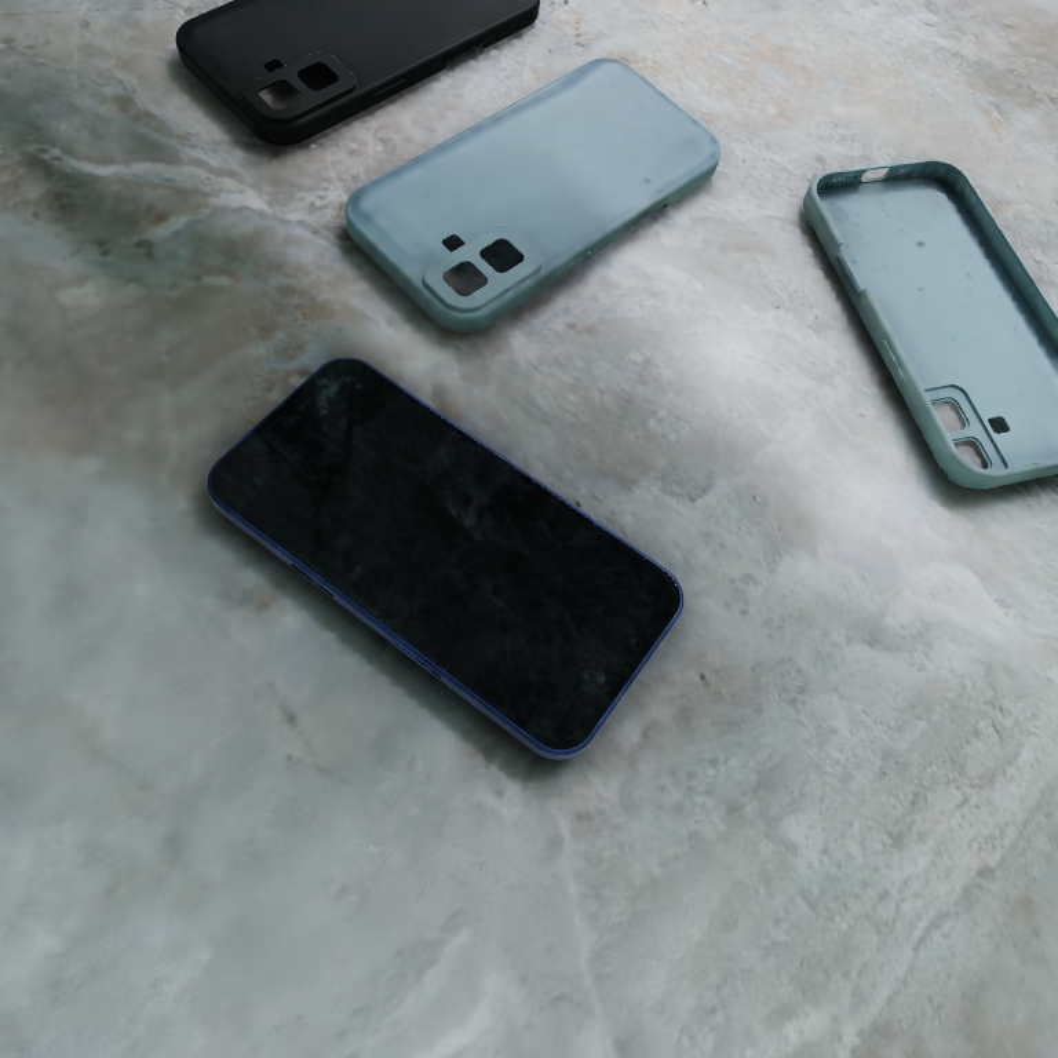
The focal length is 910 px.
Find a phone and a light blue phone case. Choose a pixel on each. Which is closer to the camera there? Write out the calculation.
Phone: at (548, 619), depth ~ 27.9 cm
Light blue phone case: at (920, 267), depth ~ 37.1 cm
Compare the depths: 27.9 < 37.1
Closer: phone
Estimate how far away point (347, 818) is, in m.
0.26
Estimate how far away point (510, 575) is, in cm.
28.4
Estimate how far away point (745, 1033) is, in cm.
24.6
